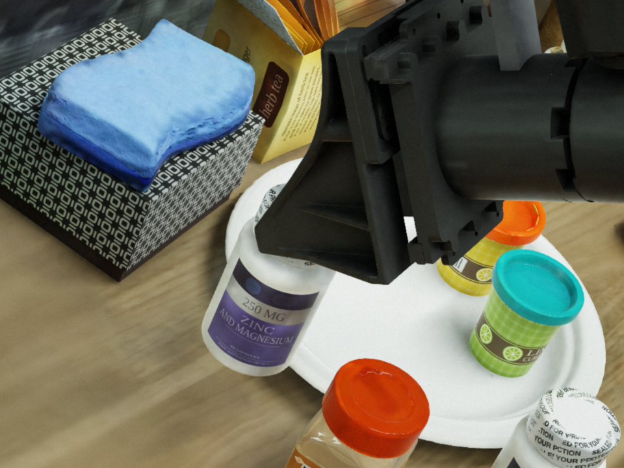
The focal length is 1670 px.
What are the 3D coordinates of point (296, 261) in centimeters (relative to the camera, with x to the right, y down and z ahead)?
(-0.7, 1.2, 72.1)

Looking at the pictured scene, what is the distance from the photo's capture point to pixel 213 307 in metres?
0.759

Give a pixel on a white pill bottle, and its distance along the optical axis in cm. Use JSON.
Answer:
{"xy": [274, 300], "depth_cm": 73.1}

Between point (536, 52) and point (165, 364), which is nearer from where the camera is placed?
point (536, 52)

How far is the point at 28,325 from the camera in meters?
0.814

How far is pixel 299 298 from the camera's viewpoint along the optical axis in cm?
73.2

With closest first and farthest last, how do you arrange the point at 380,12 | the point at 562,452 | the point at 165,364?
the point at 562,452, the point at 165,364, the point at 380,12

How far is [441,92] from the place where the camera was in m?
0.642

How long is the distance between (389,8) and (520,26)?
0.388 meters

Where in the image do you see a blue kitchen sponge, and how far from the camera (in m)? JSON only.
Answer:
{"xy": [166, 115], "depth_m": 0.834}

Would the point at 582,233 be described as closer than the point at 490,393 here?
No

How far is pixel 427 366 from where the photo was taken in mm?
886

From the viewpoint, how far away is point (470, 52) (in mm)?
662

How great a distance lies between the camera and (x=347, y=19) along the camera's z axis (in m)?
1.038

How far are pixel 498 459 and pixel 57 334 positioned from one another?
0.726 feet

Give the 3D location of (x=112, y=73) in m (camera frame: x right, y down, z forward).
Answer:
(-0.101, -0.081, 0.844)

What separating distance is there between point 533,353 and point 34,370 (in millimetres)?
267

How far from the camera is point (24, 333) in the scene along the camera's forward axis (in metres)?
0.810

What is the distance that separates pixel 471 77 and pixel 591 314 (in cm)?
32.6
